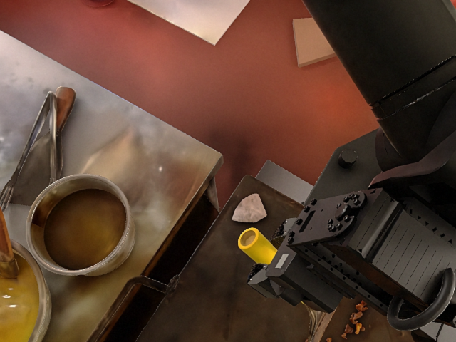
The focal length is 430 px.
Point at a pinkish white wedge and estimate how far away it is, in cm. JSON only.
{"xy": [253, 211], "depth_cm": 71.4}
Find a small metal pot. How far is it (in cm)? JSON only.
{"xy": [60, 226], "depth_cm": 68.5}
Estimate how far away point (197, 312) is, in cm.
66.2
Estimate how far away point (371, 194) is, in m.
0.257
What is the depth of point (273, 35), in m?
2.001
